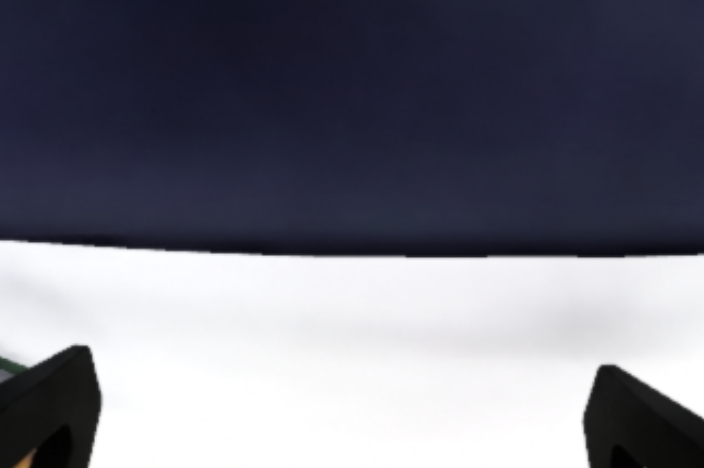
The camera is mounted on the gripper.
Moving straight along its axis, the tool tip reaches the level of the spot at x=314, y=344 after 0.3 in.
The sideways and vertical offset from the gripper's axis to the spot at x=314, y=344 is 0.2 in to the left and 0.2 in up.
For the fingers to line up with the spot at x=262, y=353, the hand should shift 0.6 in to the left.
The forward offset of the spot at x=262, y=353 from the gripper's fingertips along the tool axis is 0.4 in.
